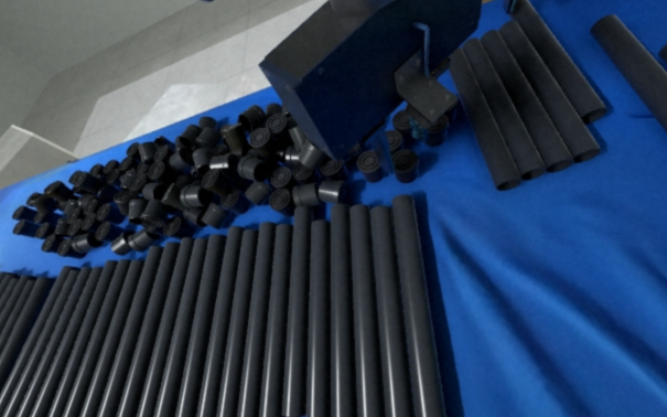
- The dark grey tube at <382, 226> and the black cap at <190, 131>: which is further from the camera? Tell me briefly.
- I'd go with the black cap.
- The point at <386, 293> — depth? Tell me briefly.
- 0.270 metres from the camera.
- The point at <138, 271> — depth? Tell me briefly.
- 0.408 metres.
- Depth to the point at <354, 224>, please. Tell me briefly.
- It's 0.314 metres away.
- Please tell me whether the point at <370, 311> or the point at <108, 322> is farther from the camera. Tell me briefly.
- I'd go with the point at <108, 322>.
